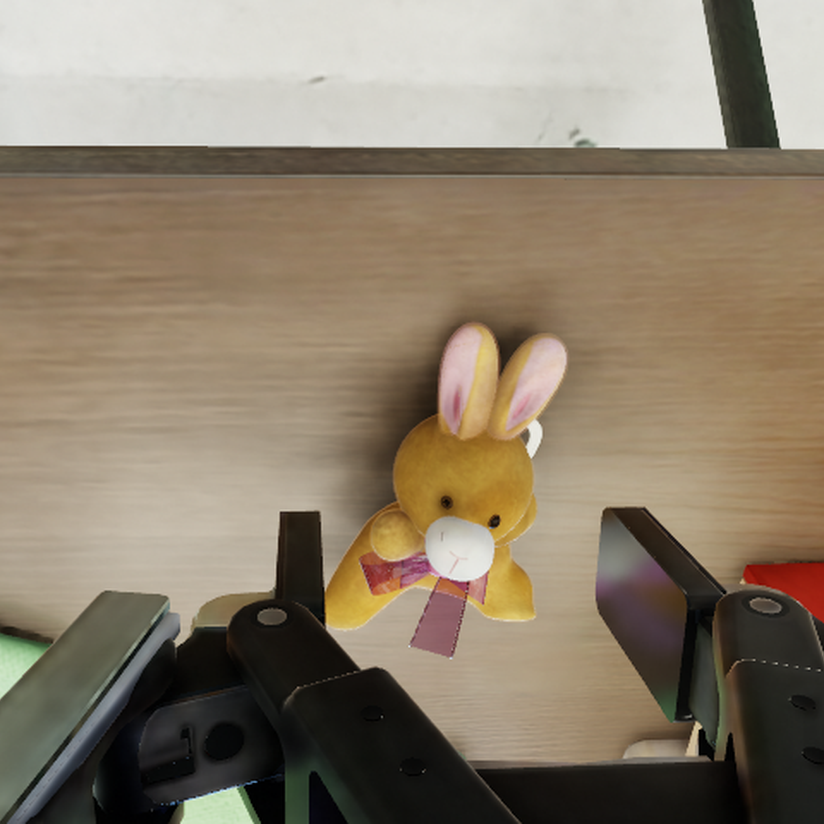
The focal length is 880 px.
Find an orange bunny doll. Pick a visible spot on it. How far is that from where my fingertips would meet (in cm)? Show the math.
Where the fingertips would meet: pixel (456, 547), depth ≈ 16.9 cm
Orange bunny doll: pixel (466, 545), depth ≈ 20.2 cm
Forward = object depth − fingertip depth = 20.2 − 16.9 = 3.3 cm
Right of the fingertips ≈ 0.7 cm
Down from the fingertips ≈ 0.4 cm
Total distance = √(forward² + right² + down²) = √(3.3² + 0.7² + 0.4²) = 3.4 cm
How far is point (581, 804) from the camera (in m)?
0.087
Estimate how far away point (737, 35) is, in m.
0.623
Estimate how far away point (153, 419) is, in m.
0.223
